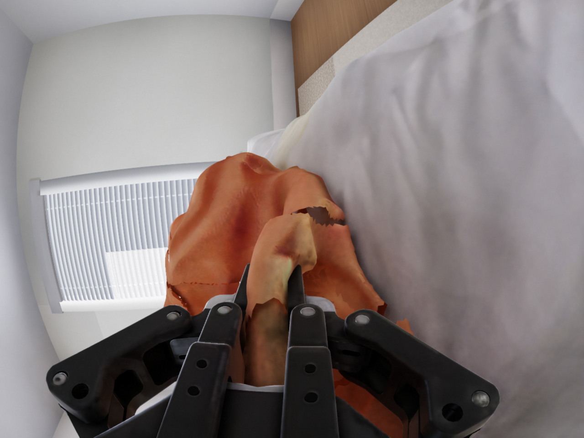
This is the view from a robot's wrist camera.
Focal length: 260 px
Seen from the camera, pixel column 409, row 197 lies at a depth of 11.6 centimeters.
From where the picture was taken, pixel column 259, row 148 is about 47.1 centimeters away.
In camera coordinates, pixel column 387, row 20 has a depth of 87.5 centimeters.
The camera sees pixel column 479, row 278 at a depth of 8.2 centimeters.
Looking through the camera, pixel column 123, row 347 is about 6.1 centimeters away.
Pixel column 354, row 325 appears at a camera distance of 7.8 centimeters.
